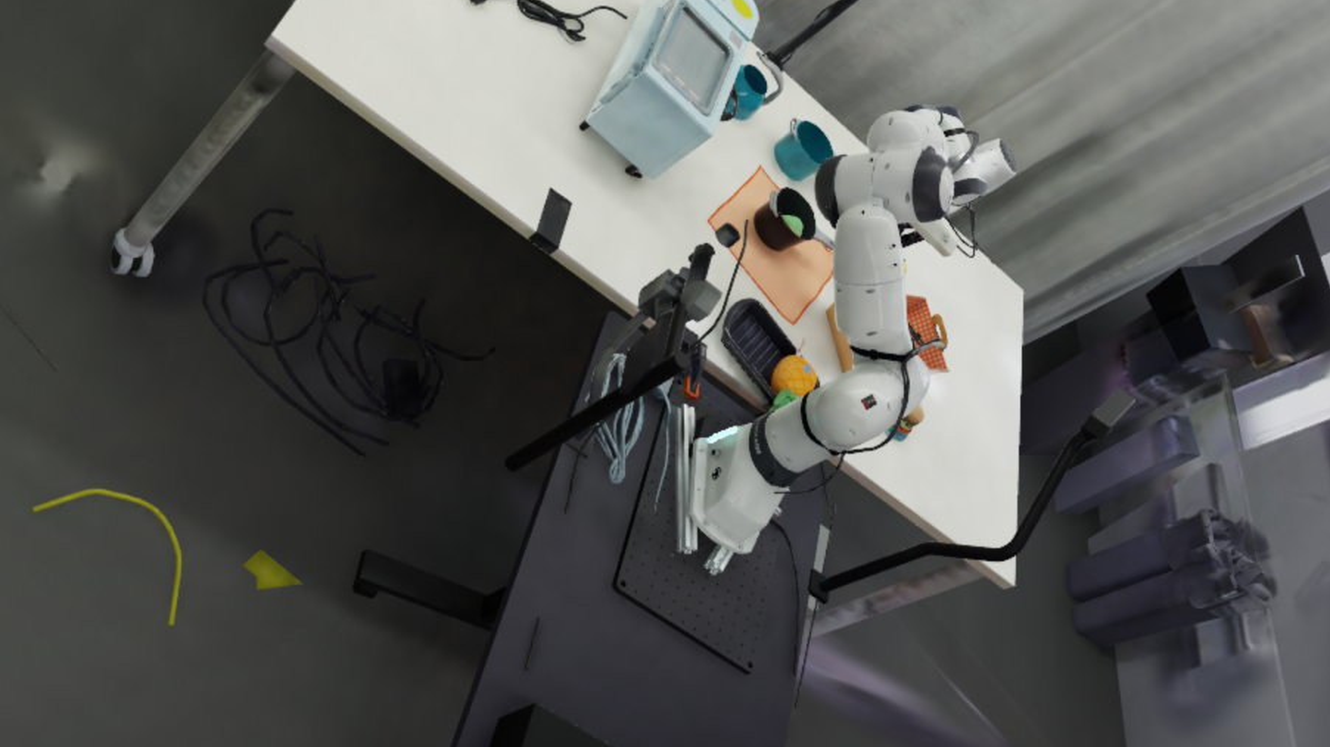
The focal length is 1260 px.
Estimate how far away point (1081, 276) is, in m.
3.461
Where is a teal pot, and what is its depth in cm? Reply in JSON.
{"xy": [789, 151], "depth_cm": 272.3}
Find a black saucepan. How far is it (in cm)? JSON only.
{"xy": [771, 232], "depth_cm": 256.5}
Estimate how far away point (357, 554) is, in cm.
257.3
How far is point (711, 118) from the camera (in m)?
2.290
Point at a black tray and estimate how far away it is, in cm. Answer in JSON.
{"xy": [754, 338], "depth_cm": 245.3}
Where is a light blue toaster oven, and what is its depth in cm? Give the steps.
Position in the image: (627, 117)
Edge pixels: (625, 38), (737, 97)
Size in pixels = √((737 − 625)² + (97 − 38)²) = 127 px
True size ≈ 23.9 cm
Depth = focal length × true size ÷ size in pixels = 1260 × 23.9 ÷ 127 = 237.1 cm
